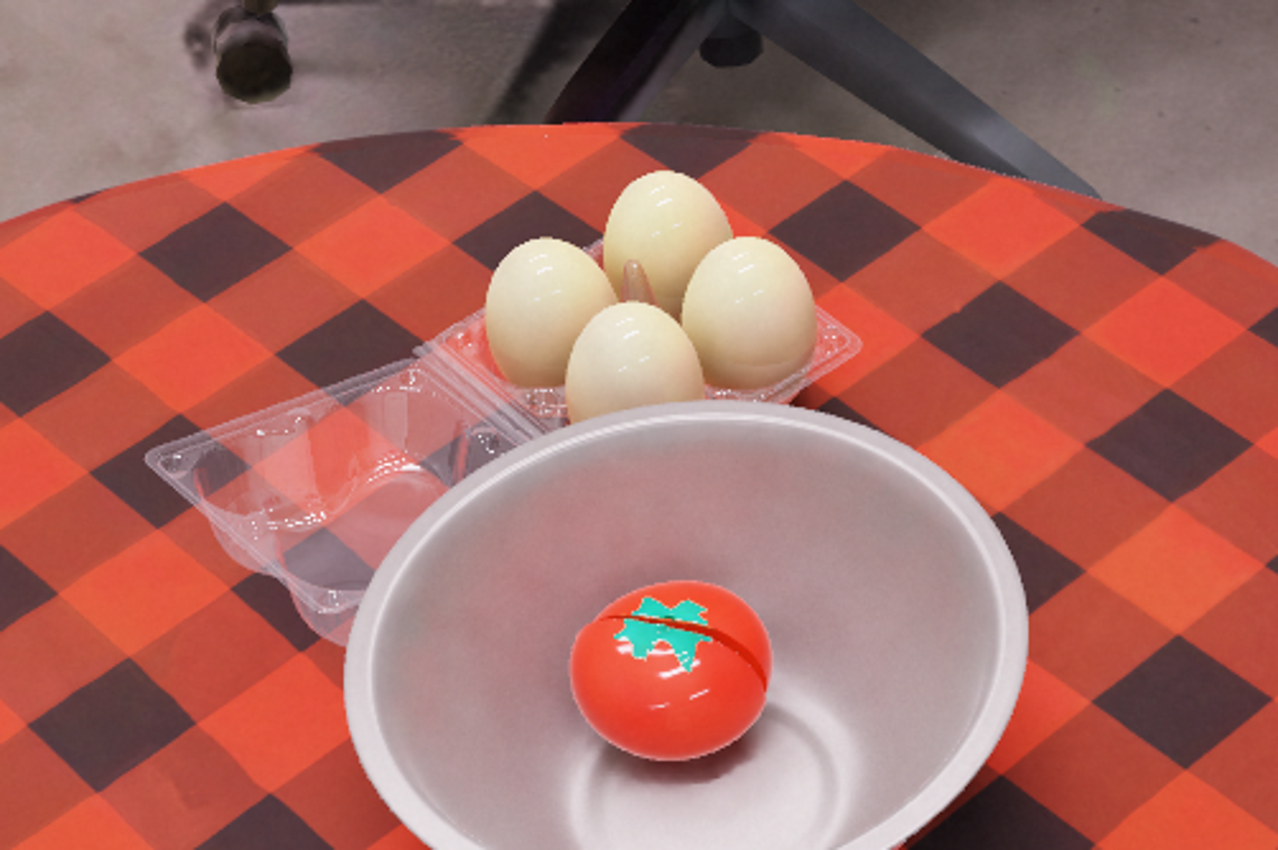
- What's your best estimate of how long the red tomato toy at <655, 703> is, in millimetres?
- approx. 58 mm
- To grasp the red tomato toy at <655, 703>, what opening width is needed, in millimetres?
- approx. 40 mm
